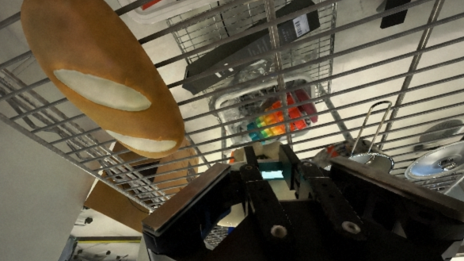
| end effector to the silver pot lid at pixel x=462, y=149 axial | 8cm |
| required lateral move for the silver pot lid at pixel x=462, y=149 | right |
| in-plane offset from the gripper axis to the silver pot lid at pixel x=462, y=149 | right by 28cm; down by 3cm |
